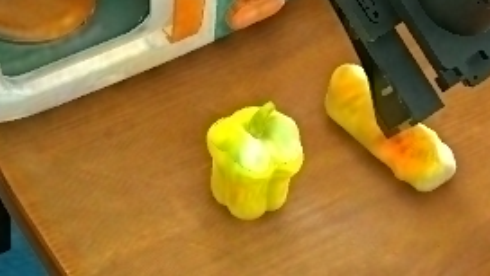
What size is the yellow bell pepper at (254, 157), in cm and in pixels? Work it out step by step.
Actual span: about 6.3 cm
Opposite edges: (241, 109), (268, 210)
Apparent span = sqrt((268 - 241)^2 + (210 - 109)^2) = 105 px
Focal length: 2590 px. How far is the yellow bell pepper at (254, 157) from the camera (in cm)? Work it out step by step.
Depth = focal length * actual span / apparent span = 2590 * 6.3 / 105 = 155.4 cm
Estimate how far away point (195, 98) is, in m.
1.549
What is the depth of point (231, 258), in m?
1.470
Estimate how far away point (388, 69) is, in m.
1.402
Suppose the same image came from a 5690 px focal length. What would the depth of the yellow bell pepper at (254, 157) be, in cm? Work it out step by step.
Depth = focal length * actual span / apparent span = 5690 * 6.3 / 105 = 341.4 cm
